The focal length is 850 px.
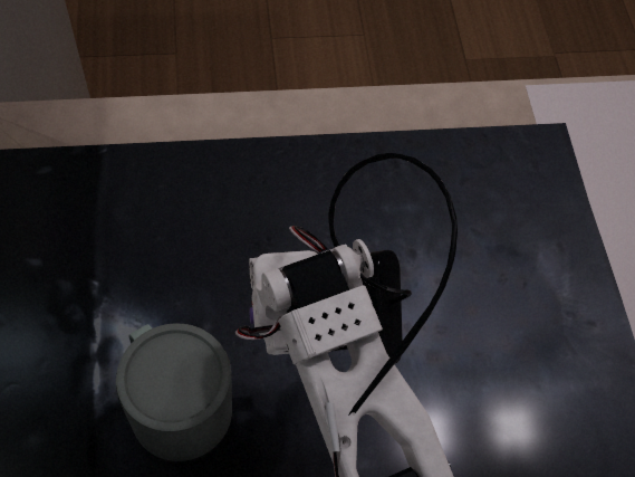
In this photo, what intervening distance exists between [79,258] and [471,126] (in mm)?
428

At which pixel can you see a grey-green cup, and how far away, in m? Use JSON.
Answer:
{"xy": [186, 406], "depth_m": 0.642}

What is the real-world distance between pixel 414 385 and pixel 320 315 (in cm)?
30.7

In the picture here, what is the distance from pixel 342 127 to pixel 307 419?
318 millimetres

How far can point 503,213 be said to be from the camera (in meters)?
0.858

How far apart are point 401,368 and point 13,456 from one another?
340 millimetres

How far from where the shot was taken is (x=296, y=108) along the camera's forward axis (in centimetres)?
90.5

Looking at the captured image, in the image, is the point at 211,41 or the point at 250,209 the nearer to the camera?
the point at 250,209

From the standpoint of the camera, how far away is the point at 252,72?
1871 millimetres

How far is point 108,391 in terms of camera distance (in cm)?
74.1

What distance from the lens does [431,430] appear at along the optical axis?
0.487 meters

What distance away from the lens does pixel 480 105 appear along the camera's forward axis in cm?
92.5

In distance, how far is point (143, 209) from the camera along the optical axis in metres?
0.832

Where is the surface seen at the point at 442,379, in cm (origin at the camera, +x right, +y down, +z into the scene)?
(11.3, 12.7, 76.8)

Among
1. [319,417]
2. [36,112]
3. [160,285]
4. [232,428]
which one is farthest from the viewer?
[36,112]

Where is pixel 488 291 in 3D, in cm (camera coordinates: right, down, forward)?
(16.4, 5.0, 81.4)

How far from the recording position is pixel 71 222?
32.25 inches
